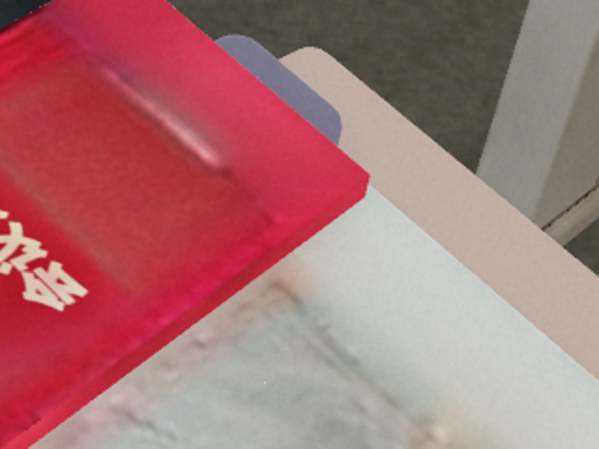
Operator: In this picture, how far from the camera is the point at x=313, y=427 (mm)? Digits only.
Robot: 614
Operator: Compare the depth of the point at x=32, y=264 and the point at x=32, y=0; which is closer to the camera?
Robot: point at x=32, y=264
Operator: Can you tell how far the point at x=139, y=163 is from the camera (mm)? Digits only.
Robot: 663
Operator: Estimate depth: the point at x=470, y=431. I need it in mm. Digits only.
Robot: 621
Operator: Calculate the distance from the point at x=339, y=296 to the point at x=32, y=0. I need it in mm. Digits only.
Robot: 237
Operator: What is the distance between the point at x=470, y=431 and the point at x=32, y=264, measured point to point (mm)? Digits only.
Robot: 169
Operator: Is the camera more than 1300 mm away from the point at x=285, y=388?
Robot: No.
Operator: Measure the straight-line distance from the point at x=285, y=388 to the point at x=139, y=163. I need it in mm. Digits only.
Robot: 108
